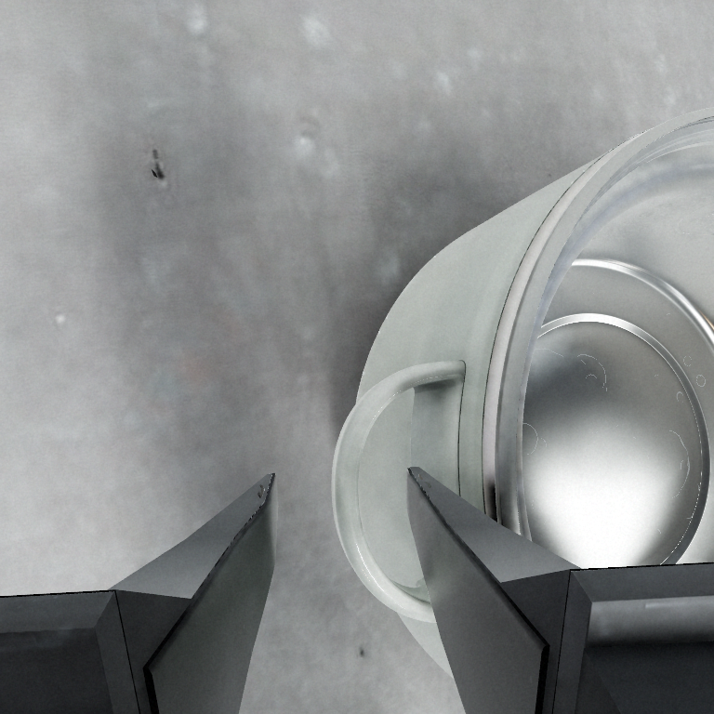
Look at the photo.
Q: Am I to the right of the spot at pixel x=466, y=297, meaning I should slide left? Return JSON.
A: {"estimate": false}
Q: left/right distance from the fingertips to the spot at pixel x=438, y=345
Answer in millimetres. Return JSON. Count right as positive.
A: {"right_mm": 32}
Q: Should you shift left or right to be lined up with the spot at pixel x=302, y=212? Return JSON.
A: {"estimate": "left"}
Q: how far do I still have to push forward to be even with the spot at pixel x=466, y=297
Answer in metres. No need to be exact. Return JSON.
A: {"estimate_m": 0.04}
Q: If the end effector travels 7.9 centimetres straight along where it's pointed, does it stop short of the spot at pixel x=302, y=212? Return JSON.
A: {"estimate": true}
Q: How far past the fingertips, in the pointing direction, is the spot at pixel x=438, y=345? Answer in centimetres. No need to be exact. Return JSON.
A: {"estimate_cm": 4}
